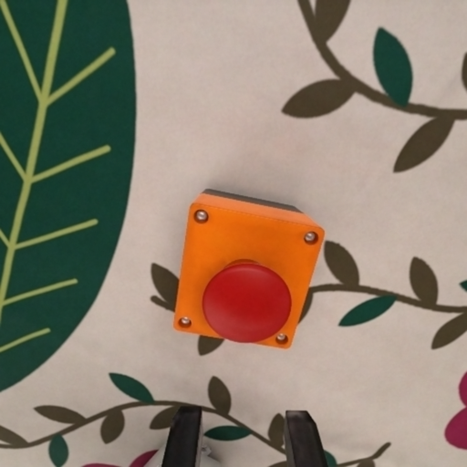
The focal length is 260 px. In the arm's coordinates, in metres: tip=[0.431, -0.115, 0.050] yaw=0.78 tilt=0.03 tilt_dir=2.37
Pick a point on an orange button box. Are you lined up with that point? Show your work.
Orange button box: at (218, 295)
Where the gripper would land: (238, 334)
Gap right in the image: about -0.010 m
Gap up in the image: about 0.041 m
Image right, in the arm's axes = (cos(yaw), sin(yaw)) = (cos(0.78), sin(0.78)) = (0.711, 0.703)
Image up, in the arm's axes = (-sin(yaw), cos(yaw)) = (-0.703, 0.711)
Move = gap right * image right + gap up * image up = -0.010 * (0.711, 0.703) + 0.041 * (-0.703, 0.711) = (-0.036, 0.022) m
Target = tip + move = (0.431, -0.115) + (-0.036, 0.022) = (0.395, -0.093) m
Length of the move = sqrt((-0.036)^2 + 0.022^2) = 0.042 m
Lined up (within 0.02 m)? 0.042 >= 0.02, so no
